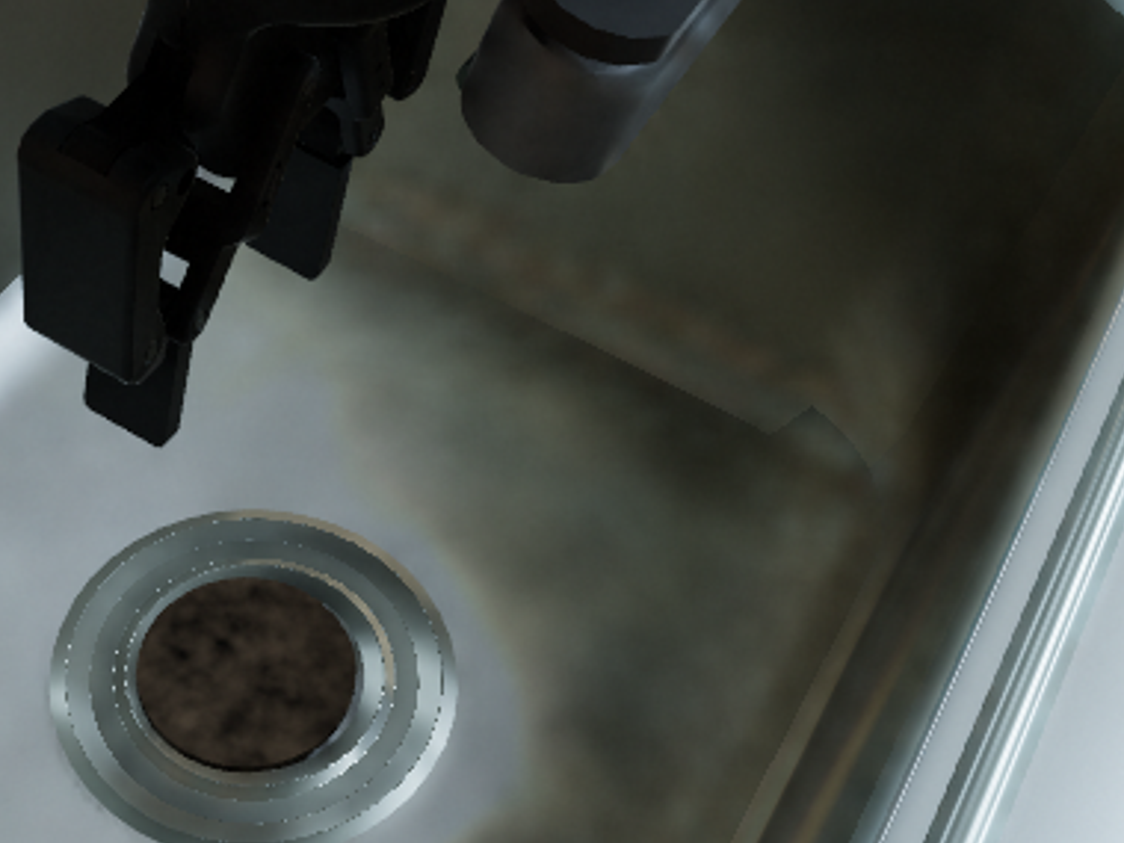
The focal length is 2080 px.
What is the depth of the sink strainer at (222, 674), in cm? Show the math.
True size ≈ 5.7 cm
Edges: (136, 674), (354, 674)
Size in pixels = 354 - 136 = 218 px
Depth = focal length × true size / size in pixels = 2080 × 5.7 / 218 = 54.4 cm
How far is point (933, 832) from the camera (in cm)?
33.3
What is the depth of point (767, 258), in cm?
59.7
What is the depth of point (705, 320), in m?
0.62
